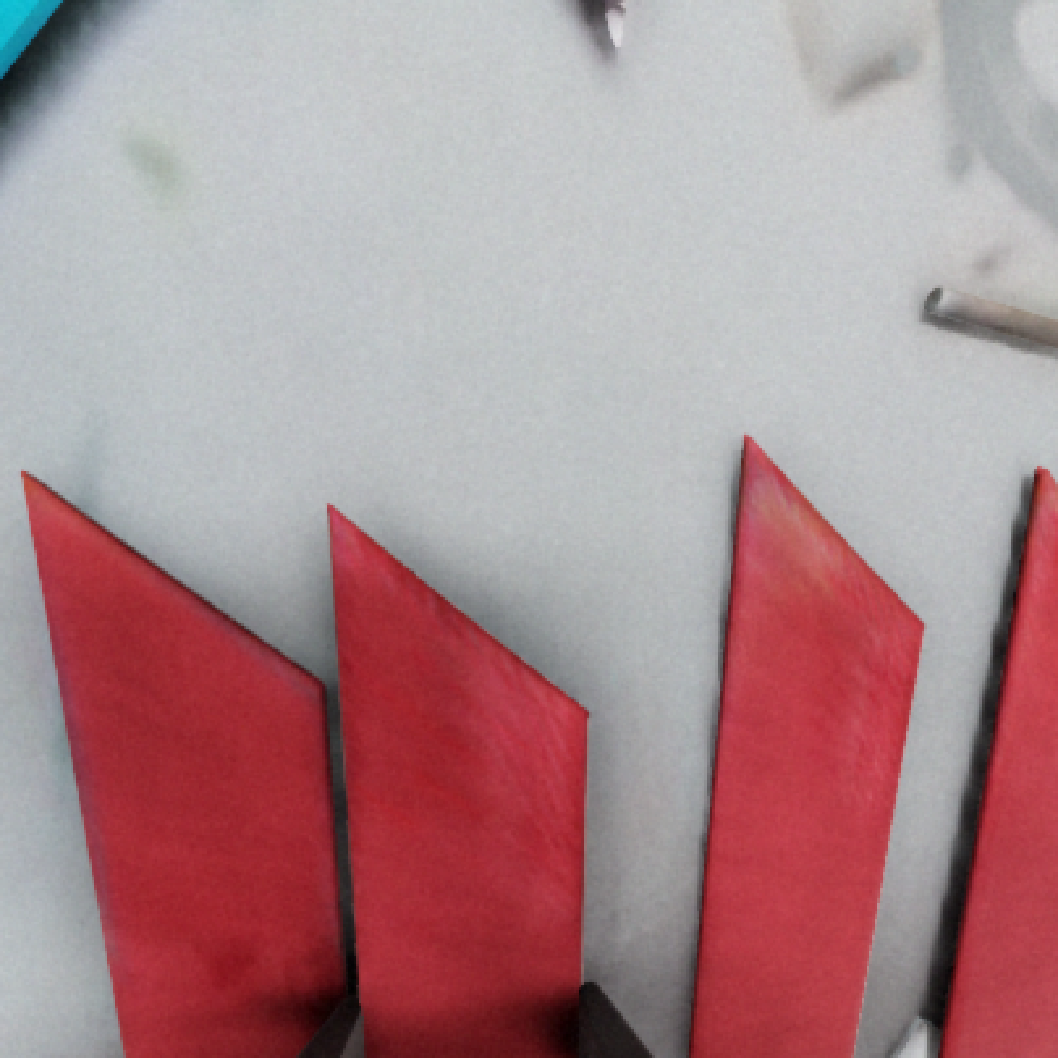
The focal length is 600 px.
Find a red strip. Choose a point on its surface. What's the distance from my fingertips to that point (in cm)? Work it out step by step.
Where the fingertips would meet: at (474, 1020), depth ≈ 9.4 cm
Red strip: at (475, 912), depth ≈ 8.6 cm
Ahead = object depth - fingertip depth = 8.6 - 9.4 = -0.8 cm
Right of the fingertips ≈ 0.1 cm
Down from the fingertips ≈ -2.1 cm
Distance = sqrt(ahead^2 + right^2 + down^2) = sqrt((-0.8)^2 + 0.1^2 + (-2.1)^2) = 2.2 cm
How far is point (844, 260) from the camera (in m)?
0.08
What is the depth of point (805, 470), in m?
0.09
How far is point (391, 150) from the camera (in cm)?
7.2
